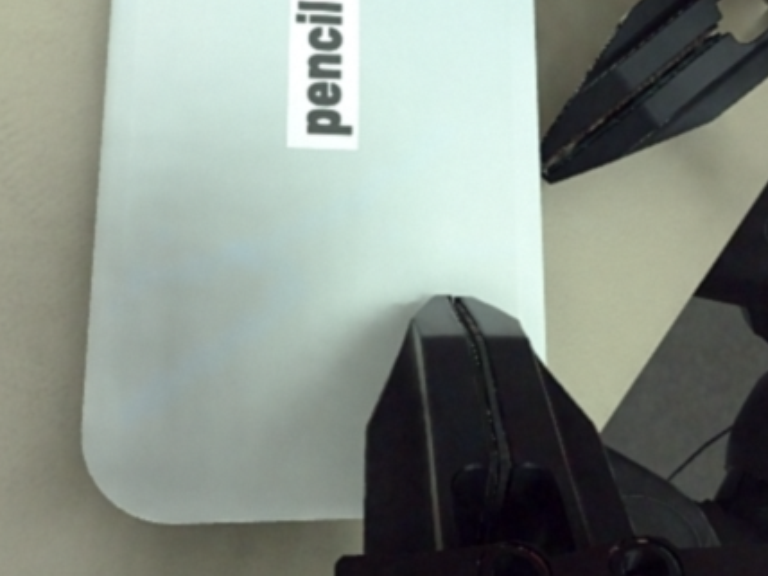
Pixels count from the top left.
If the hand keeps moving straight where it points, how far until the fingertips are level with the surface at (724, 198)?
3.4 inches
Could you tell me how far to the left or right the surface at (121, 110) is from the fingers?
2.5 inches left
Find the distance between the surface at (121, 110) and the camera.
5.1 inches
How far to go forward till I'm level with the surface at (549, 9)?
4.5 inches
